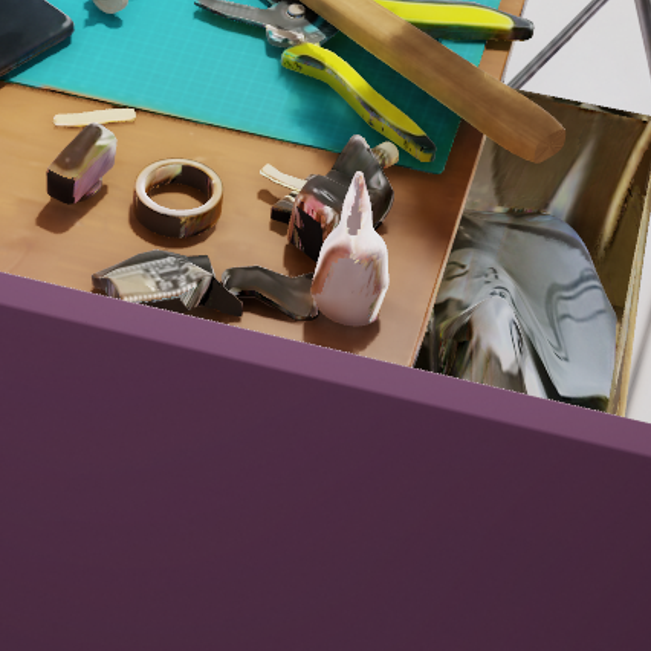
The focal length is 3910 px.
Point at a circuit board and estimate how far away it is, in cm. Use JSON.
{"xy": [182, 285], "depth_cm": 190.1}
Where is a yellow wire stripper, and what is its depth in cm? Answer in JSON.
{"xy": [300, 20], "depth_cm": 207.6}
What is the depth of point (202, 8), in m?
2.081
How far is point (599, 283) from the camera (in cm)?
224.0
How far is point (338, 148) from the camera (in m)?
2.013
